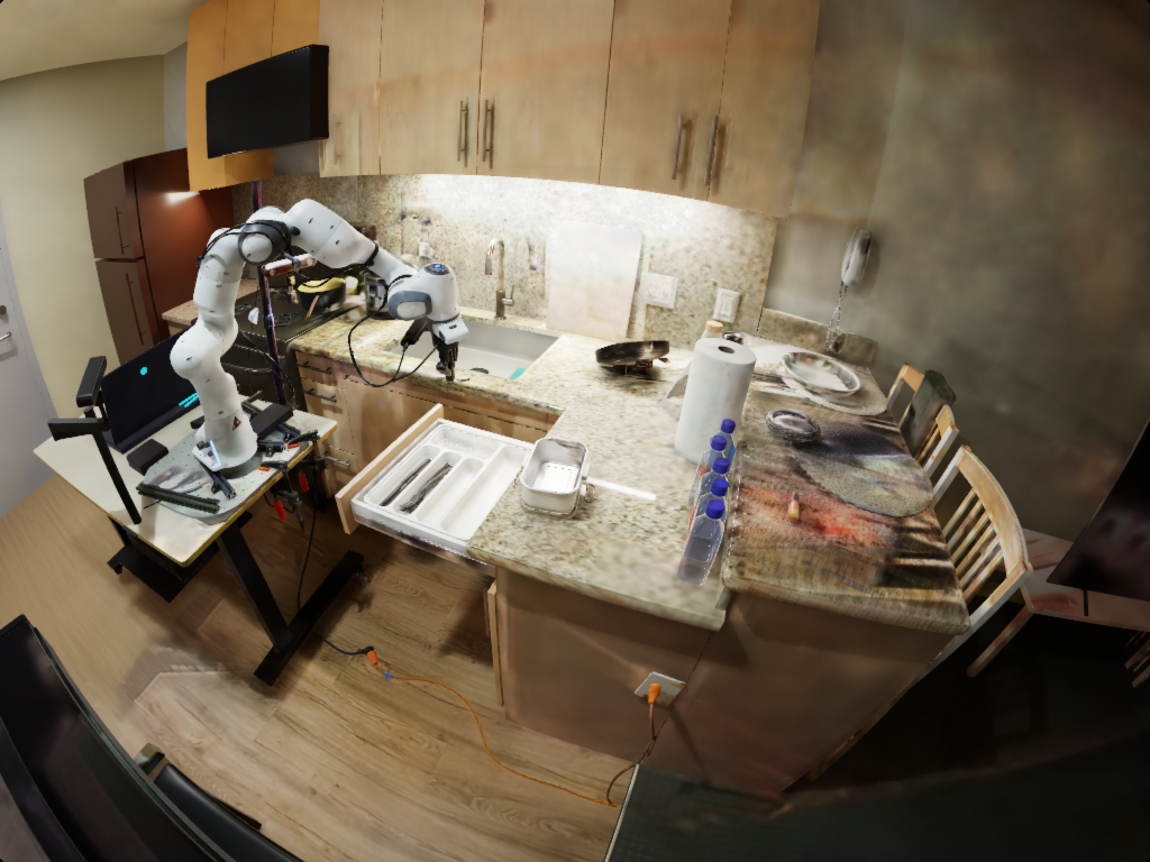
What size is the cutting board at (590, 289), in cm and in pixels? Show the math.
Physical size ≈ 41.6 cm
Edges: (583, 335), (601, 225)
Size in the image = √((601 - 583)² + (335 - 225)²) = 111 px
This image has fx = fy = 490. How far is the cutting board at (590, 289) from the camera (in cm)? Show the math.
Depth = focal length · physical size / size in the image = 490 · 41.6 / 111 = 183.6 cm
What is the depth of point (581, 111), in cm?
120.7
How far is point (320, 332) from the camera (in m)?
1.711
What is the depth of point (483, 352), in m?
1.977
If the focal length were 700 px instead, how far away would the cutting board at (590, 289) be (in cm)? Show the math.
Depth = focal length · physical size / size in the image = 700 · 41.6 / 111 = 262.3 cm
